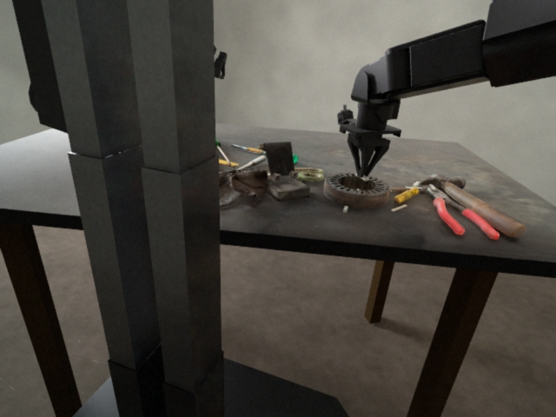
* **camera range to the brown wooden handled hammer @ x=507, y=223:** 59 centimeters
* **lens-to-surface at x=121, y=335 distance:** 47 centimeters
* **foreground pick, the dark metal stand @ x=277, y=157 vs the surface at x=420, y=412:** The dark metal stand @ x=277, y=157
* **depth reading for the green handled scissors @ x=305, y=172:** 80 centimeters
